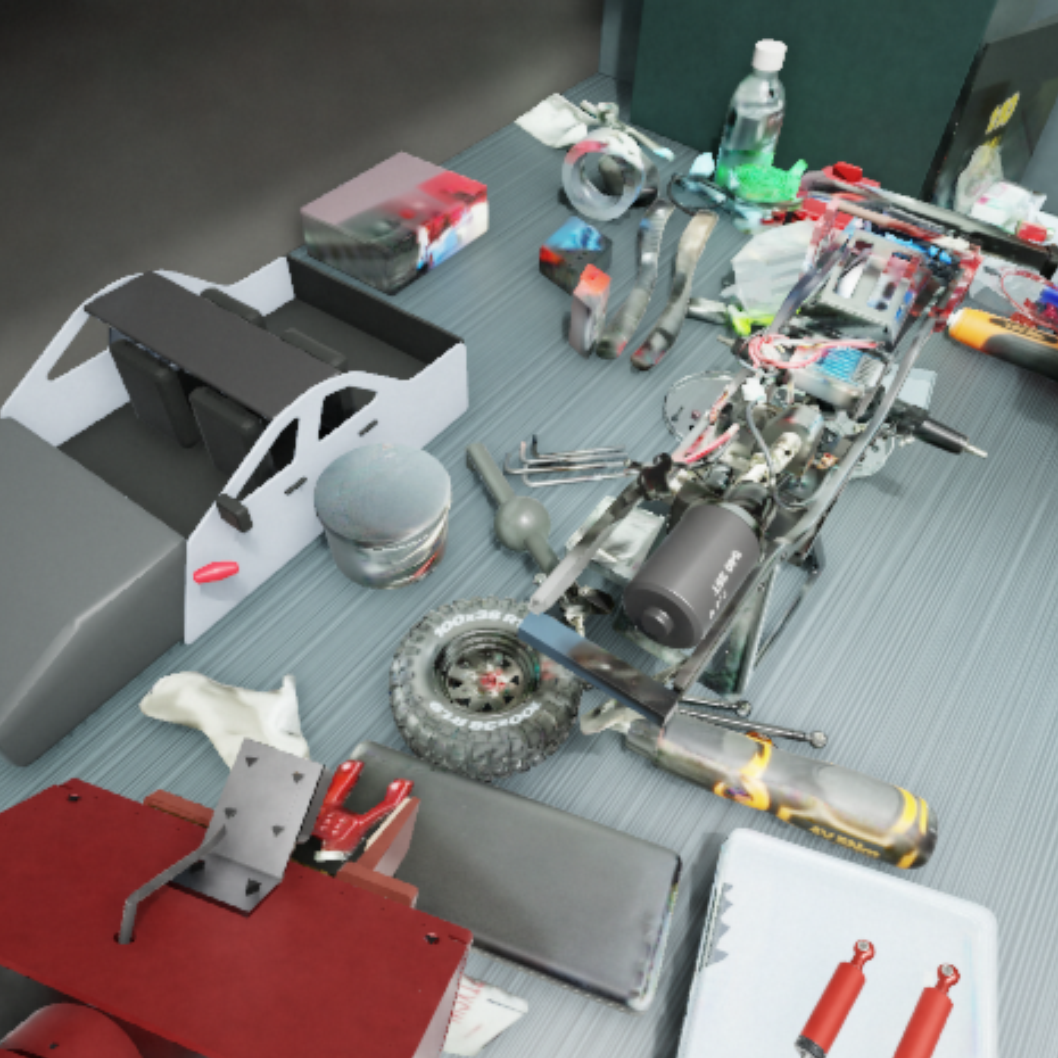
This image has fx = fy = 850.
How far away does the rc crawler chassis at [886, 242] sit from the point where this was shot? 46.0 centimetres
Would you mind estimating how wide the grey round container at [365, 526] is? 7.4 centimetres
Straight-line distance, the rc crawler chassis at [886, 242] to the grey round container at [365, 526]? 32.5 centimetres
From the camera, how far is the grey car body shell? 42.0 centimetres
